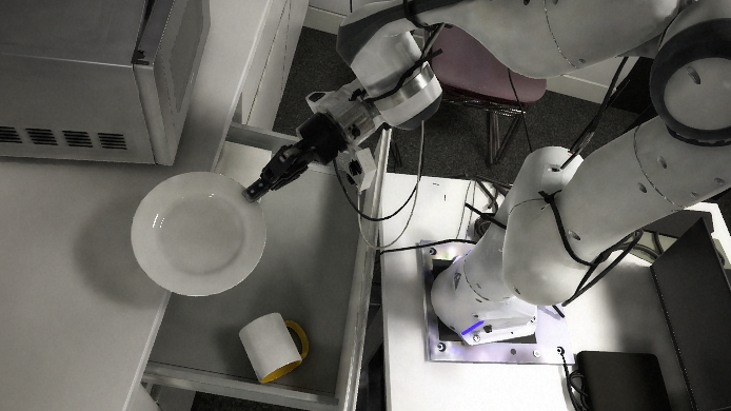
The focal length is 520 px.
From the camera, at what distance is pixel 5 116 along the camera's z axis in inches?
29.35

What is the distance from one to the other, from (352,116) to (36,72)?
0.423m

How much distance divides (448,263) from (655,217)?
507mm

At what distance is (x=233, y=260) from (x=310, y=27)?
75.38 inches

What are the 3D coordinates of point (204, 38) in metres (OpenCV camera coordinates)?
(-0.316, -0.328, 1.025)

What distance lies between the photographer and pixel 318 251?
1096mm

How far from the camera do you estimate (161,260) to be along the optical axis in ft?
2.415

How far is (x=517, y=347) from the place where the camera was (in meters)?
1.015

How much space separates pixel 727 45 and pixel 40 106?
813 millimetres

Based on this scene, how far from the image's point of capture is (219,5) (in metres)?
1.122

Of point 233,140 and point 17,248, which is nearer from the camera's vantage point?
point 17,248

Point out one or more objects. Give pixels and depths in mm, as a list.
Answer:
- laptop (713, 376): 966 mm
- white mug (265, 333): 905 mm
- white plate (181, 234): 763 mm
- flat black square (606, 372): 1006 mm

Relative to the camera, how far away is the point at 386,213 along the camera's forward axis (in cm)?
112.2

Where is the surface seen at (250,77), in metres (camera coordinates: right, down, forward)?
(-0.258, -0.286, 1.165)

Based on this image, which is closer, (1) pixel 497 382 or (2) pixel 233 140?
(1) pixel 497 382

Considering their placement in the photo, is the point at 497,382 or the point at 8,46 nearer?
the point at 8,46

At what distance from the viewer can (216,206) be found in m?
0.790

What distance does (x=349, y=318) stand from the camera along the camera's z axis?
1003mm
